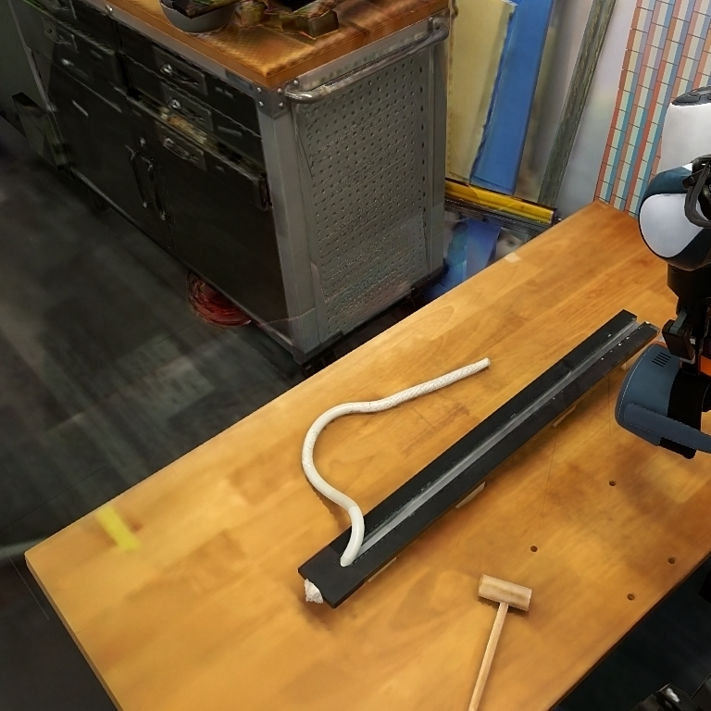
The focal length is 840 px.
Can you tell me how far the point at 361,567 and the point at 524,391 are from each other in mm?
369

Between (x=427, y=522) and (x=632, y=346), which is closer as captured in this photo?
(x=427, y=522)

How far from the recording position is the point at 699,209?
2.511 feet

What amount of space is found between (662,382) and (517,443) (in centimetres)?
21.3

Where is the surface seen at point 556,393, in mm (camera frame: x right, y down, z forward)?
(293, 56, 1226)

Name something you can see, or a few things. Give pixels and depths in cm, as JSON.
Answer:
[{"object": "wooden mallet", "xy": [517, 595], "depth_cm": 103.3}, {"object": "long black beam", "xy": [540, 397], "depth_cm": 122.5}, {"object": "white rope", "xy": [343, 409], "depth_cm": 128.0}]

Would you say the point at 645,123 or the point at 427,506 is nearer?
the point at 427,506

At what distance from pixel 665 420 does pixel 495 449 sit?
233 mm

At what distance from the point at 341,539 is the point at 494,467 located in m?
0.23

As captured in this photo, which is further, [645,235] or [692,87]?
[692,87]

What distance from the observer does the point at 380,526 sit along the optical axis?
3.561 feet

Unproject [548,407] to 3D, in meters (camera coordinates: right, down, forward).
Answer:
(0.277, 0.075, 1.208)

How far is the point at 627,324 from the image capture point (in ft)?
4.31

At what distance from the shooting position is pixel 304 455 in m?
1.22

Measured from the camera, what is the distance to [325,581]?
103.3 cm

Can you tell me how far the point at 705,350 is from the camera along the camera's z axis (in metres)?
1.06

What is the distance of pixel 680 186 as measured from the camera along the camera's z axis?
779 mm

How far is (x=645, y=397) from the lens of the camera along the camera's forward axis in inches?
41.56
